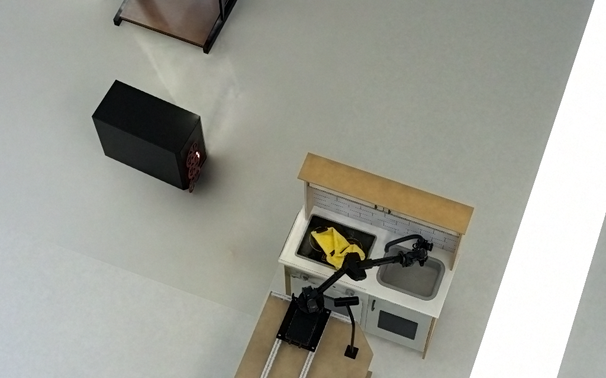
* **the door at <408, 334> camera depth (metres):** 4.8
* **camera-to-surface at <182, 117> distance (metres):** 5.1
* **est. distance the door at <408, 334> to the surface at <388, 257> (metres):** 0.6
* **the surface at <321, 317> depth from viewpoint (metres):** 4.5
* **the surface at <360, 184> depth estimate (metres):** 4.3
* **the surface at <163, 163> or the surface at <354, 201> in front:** surface at <354, 201>
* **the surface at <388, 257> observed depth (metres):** 4.3
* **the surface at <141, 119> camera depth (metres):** 5.1
